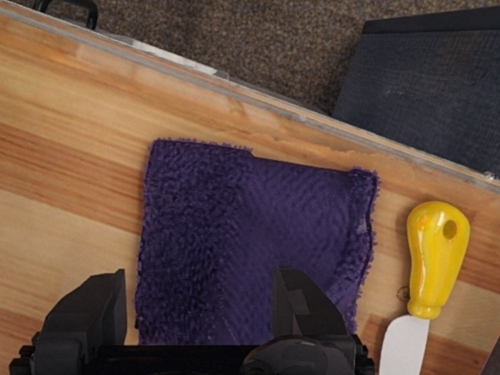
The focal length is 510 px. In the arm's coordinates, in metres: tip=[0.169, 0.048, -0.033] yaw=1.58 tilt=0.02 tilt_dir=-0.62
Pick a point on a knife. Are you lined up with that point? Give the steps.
Knife: at (435, 281)
Where the gripper would land: (207, 248)
Gap right in the picture ~ 0.103 m
Gap up in the picture ~ -0.016 m
Picture right, in the arm's axes = (cos(yaw), sin(yaw)) = (cos(1.58), sin(1.58)) = (-0.009, 1.000)
Picture up, in the arm's axes = (-sin(yaw), cos(yaw)) = (-1.000, -0.009)
Move = gap right * picture right + gap up * picture up = 0.103 * (-0.009, 1.000) + (-0.016) * (-1.000, -0.009) = (0.015, 0.103) m
Target = tip + move = (0.169, 0.048) + (0.015, 0.103) = (0.184, 0.151) m
Distance to move = sqrt(0.015**2 + 0.103**2) = 0.104 m
Lined up (within 0.02 m)? 0.104 >= 0.02, so no
